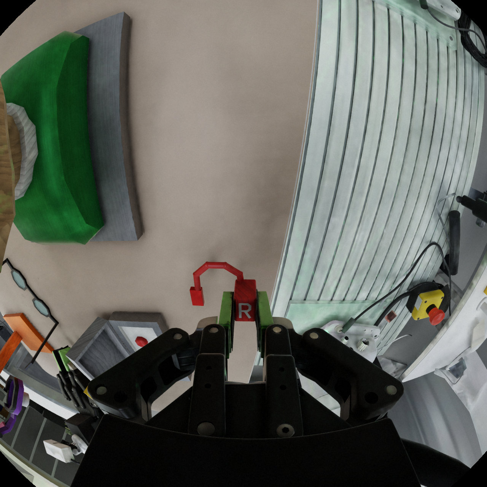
how much to nudge the hand left or right for the spectacles at (18, 275)
(in cm) Format: JSON Positive means right.
=> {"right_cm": -35.4}
Range to the spectacles at (18, 275)? (in cm) Format: JSON
=> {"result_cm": 21.3}
